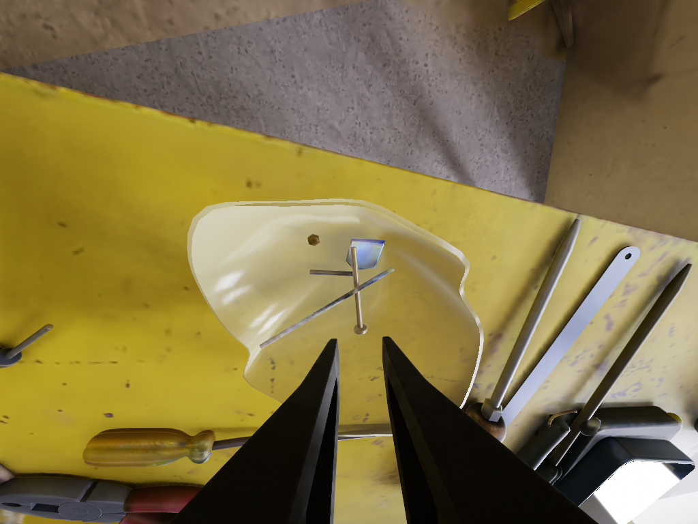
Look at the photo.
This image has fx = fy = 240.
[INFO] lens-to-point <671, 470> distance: 179 mm
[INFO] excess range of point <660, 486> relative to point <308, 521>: 119 mm
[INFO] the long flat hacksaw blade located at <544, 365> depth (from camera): 166 mm
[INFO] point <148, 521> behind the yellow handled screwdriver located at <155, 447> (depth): 37 mm
